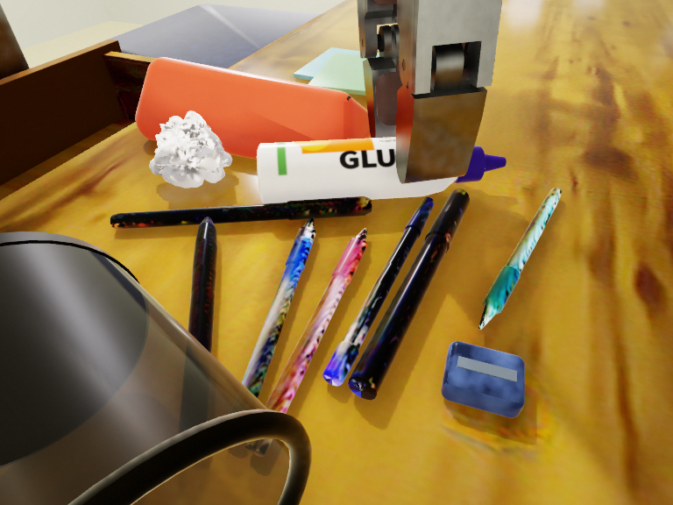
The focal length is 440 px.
Which is at less depth: the blue pen at (286, 293) or the spot at (393, 344)?
Answer:
spot at (393, 344)
Which is at less depth: the small blue sharpener at (491, 387) or the black pen at (361, 329)?
Answer:
small blue sharpener
Which is at less depth: the teal pen at (498, 303) or the spot at (308, 98)?
Answer:
teal pen at (498, 303)
Which is at less depth: the spot at (228, 71) or the black marker at (385, 353)?
Answer:
black marker at (385, 353)
Which is at less depth: the spot at (308, 454) or the spot at (73, 74)?
Answer:
spot at (308, 454)
Which is at less depth: the spot at (211, 98) or the spot at (423, 103)?
Answer:
spot at (423, 103)
what's the real distance the small blue sharpener at (491, 387) to the black pen at (361, 329)
Give it in cm. Digits only.
Answer:
5.6
